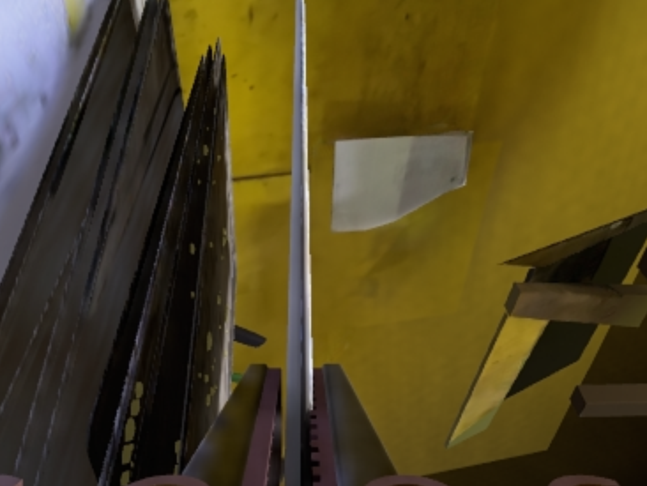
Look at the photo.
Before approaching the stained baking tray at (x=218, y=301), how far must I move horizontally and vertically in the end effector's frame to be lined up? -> left by 7.3cm and down by 3.5cm
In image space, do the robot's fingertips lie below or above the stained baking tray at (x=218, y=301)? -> below
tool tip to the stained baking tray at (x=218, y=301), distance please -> roughly 36.6cm
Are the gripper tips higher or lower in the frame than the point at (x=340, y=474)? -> higher
